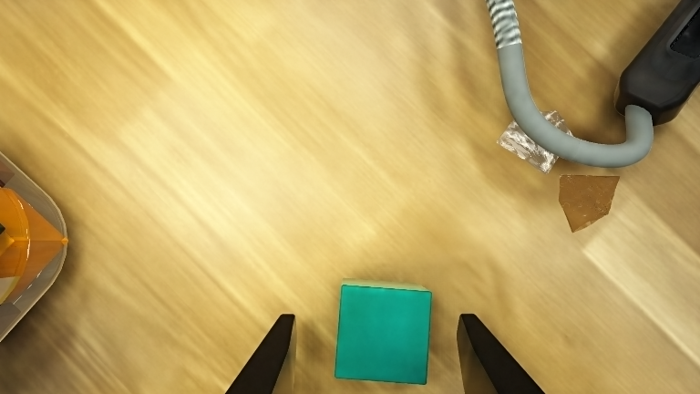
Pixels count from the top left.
In this image, the depth of the small green cube at (367, 319) is roughly 131 millimetres.
Measured in 3D, the distance from the surface at (20, 392) to the small green cube at (367, 319) is 117 millimetres.
The Euclidean distance from the surface at (320, 367) to the surface at (157, 105) measures 103 millimetres.
Along the camera's viewing axis, the surface at (325, 345) is 156 millimetres out.
The segment joining the surface at (325, 345) and the surface at (694, 189) has a length of 135 millimetres.
Looking through the camera, the surface at (694, 189) is about 161 millimetres away.
From the viewpoint of this photo, the surface at (116, 240) is 159 millimetres away.
From where the picture was taken, the surface at (20, 392) is about 154 millimetres away.
